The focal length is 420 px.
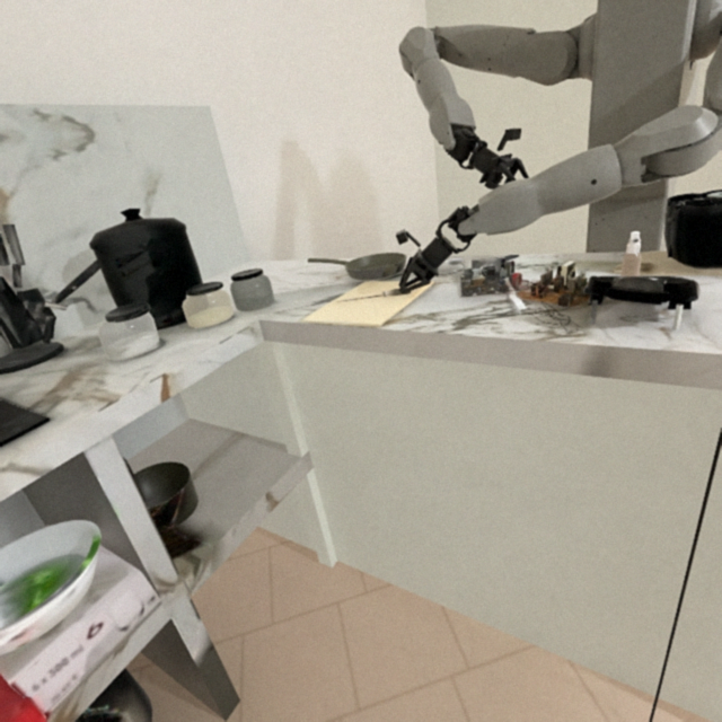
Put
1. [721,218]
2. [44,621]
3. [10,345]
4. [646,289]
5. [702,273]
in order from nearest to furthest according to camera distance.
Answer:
1. [646,289]
2. [44,621]
3. [721,218]
4. [702,273]
5. [10,345]

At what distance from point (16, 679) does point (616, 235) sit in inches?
65.93

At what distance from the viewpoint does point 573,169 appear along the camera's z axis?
34.10 inches

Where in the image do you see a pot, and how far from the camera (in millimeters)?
(159, 494), 1282 millimeters

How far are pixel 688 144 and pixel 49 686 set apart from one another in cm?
155.7

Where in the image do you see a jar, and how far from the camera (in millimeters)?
(252, 282), 1168 millimeters

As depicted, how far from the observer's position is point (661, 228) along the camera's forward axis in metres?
1.131

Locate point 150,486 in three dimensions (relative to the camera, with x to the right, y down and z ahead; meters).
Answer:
(-0.635, 0.380, 1.277)

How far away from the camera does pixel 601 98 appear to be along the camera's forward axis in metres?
1.043

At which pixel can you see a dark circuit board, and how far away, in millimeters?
(493, 270), 1119 millimeters

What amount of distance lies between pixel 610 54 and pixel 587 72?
11.6cm

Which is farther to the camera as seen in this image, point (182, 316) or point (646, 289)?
point (182, 316)

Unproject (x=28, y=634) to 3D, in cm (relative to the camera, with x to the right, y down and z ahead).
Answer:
(-58.9, 48.5, 75.0)

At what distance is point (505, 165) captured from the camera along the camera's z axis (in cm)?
110.4

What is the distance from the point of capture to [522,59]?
1.176 meters

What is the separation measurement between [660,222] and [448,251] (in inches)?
23.88

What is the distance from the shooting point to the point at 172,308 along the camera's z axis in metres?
1.152

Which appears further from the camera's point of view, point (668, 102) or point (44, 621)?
point (668, 102)

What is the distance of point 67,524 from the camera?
922 mm

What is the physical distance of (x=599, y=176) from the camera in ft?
2.791
